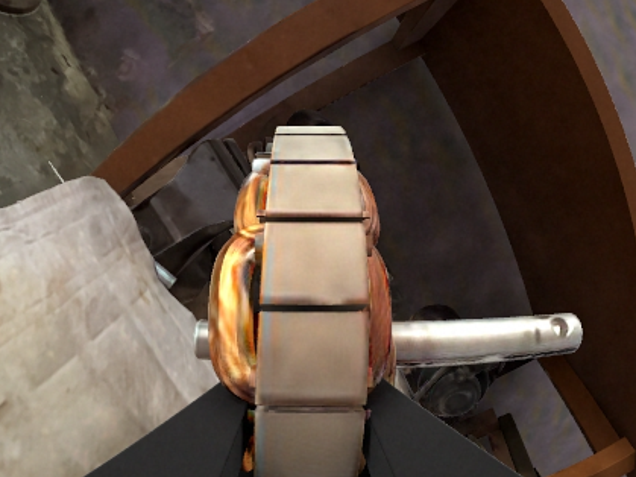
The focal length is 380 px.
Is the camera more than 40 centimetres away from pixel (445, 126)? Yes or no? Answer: yes
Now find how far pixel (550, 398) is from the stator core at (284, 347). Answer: 128.7 centimetres
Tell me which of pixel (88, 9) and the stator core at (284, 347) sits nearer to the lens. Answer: the stator core at (284, 347)
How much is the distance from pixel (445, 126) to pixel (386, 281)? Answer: 86.1 centimetres
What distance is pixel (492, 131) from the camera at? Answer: 62.8 centimetres
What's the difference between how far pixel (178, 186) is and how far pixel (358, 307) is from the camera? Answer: 30.5 centimetres
